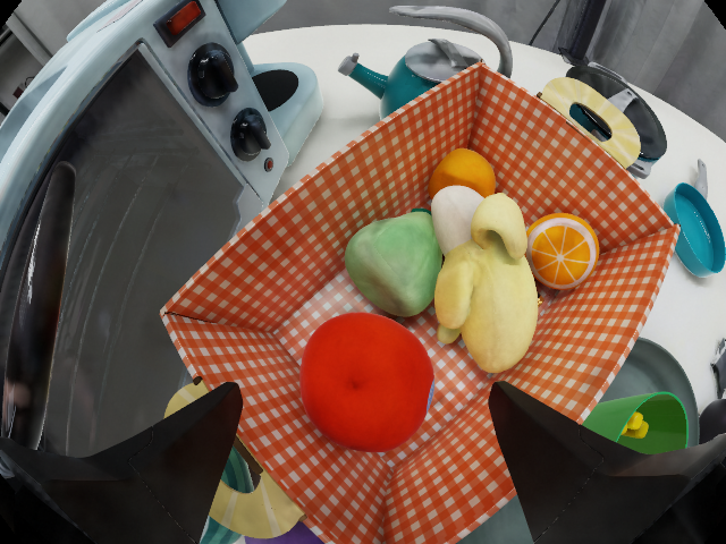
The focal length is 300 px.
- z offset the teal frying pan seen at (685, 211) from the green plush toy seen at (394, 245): 5 centimetres
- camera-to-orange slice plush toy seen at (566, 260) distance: 17 centimetres
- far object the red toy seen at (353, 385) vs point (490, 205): point (490, 205)
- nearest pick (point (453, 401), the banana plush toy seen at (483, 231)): the banana plush toy seen at (483, 231)
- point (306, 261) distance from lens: 19 centimetres
